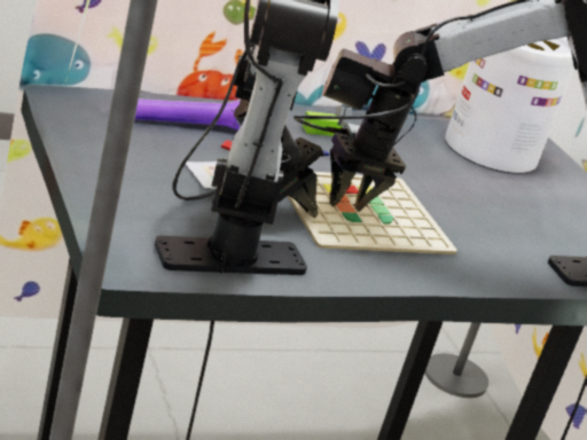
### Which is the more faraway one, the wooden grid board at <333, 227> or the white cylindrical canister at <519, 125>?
the white cylindrical canister

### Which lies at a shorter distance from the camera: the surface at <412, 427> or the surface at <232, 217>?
the surface at <232, 217>

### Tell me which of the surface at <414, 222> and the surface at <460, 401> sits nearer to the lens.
the surface at <414, 222>

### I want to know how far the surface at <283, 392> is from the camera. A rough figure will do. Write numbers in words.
two hundred fifty-eight centimetres

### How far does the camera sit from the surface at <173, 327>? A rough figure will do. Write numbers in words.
two hundred seventy centimetres

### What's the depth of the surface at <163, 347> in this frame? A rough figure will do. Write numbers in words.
two hundred sixty-two centimetres

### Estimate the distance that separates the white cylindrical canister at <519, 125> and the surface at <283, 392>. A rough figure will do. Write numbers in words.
ninety centimetres

